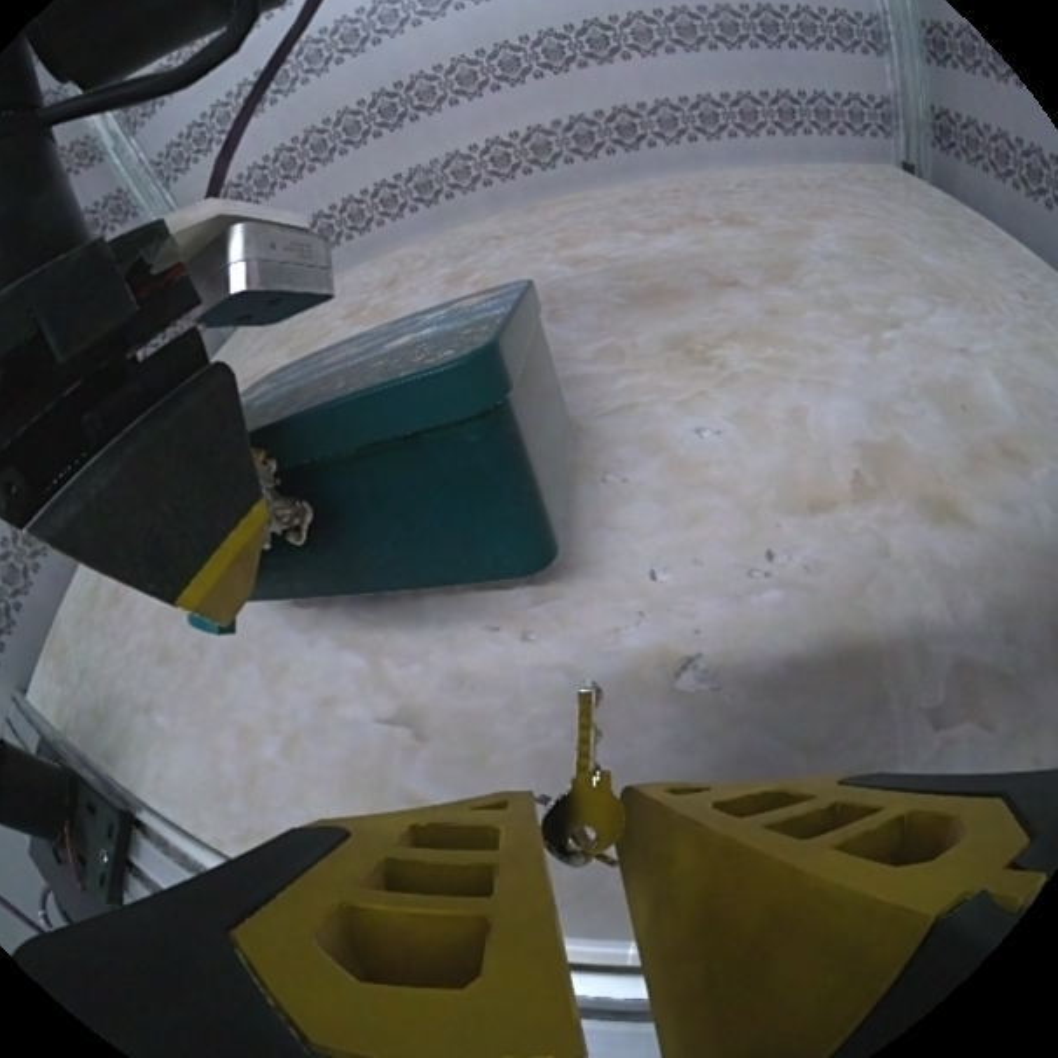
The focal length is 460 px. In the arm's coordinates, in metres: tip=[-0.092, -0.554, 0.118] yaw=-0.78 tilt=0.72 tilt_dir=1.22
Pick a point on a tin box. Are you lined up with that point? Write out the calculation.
Tin box: at (458, 439)
Spot straight below the gripper: (625, 809)
Error right in the picture ≈ -0.023 m
Error up in the picture ≈ 0.089 m
Picture right, in the arm's axes = (cos(yaw), sin(yaw)) = (cos(-0.78), sin(-0.78)) = (0.711, -0.703)
Picture up, in the arm's axes = (-sin(yaw), cos(yaw)) = (0.703, 0.711)
Move = error right × picture right + error up × picture up = -0.023 × (0.711, -0.703) + 0.089 × (0.703, 0.711) = (0.046, 0.079) m
Goal = tip + move = (-0.092, -0.554) + (0.046, 0.079) = (-0.046, -0.475) m
Length of the move = √(0.046² + 0.079²) = 0.091 m
Lined up (within 0.02 m)? 0.091 ≥ 0.02, so no
